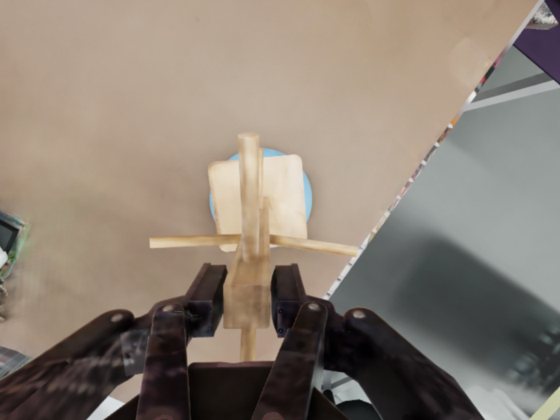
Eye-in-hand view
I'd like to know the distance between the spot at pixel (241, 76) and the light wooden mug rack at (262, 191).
264 millimetres
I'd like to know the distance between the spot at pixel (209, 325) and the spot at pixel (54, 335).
639 millimetres
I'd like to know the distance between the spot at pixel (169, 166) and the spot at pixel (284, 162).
218 millimetres
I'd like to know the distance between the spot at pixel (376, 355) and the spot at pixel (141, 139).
511 millimetres
